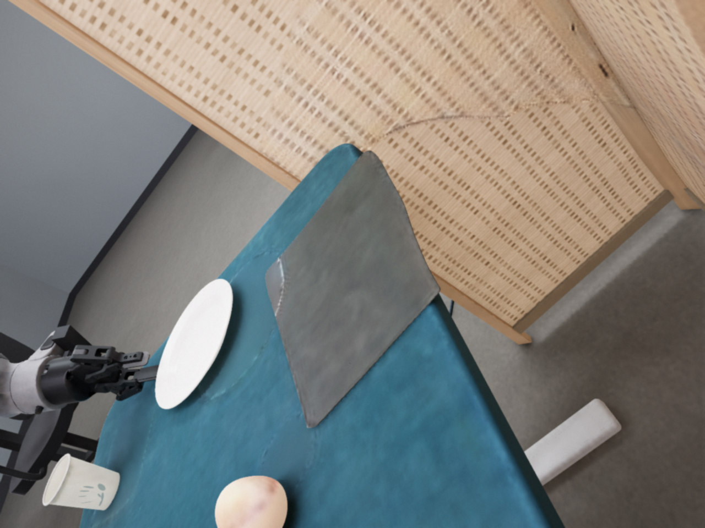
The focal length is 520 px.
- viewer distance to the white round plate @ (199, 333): 80.8 centimetres
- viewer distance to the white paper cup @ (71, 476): 73.7 centimetres
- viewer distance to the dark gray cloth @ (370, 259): 55.3 centimetres
